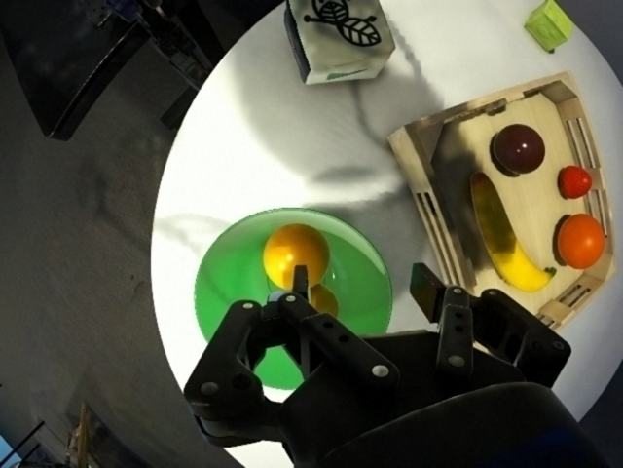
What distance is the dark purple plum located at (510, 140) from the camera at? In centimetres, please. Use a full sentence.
The camera is separated from the dark purple plum located at (510, 140) by 22.4cm.
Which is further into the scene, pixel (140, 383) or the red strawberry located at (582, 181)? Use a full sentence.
Looking at pixel (140, 383) and the red strawberry located at (582, 181), the one further back is pixel (140, 383).
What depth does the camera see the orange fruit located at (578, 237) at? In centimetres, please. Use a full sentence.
The distance between the lens and the orange fruit located at (578, 237) is 22.6cm.
